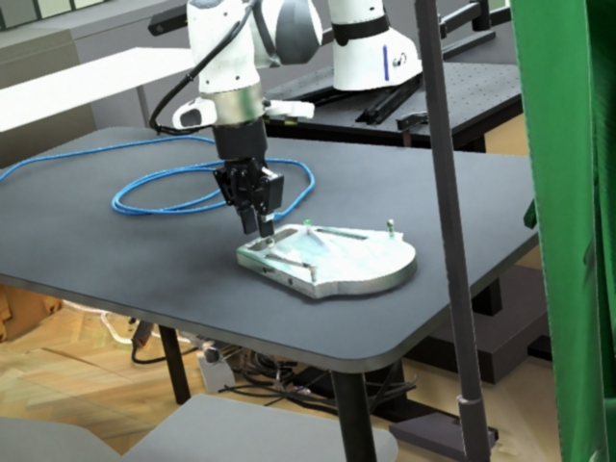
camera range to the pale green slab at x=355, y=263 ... 1.4 m
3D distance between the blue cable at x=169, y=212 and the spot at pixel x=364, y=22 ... 0.6 m
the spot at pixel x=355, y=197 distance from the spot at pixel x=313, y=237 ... 0.2 m
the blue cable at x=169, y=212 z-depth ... 1.7 m
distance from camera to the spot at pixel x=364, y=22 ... 2.1 m
